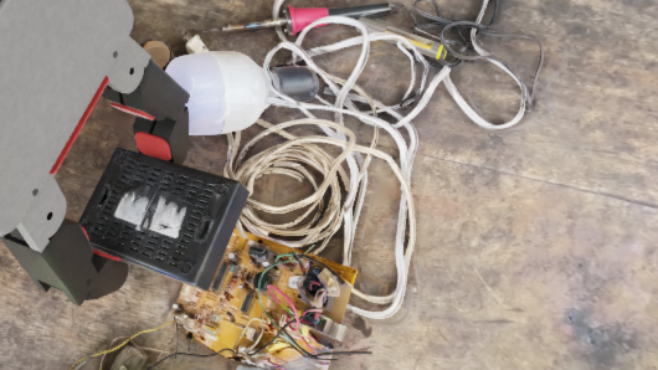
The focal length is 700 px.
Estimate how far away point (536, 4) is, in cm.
77.8
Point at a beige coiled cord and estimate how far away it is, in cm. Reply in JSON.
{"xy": [313, 152], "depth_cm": 69.8}
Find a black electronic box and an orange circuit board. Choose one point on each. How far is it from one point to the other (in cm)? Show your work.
Black electronic box: pixel (174, 201), depth ~ 60.2 cm
Orange circuit board: pixel (266, 312), depth ~ 63.3 cm
Offset in the image plane ~ 12.9 cm
Depth offset = 63.3 - 60.2 = 3.1 cm
Distance = sqrt(offset in the image plane**2 + depth offset**2) = sqrt(12.9**2 + 3.1**2) = 13.3 cm
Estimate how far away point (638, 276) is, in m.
0.658
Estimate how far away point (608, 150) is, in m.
0.709
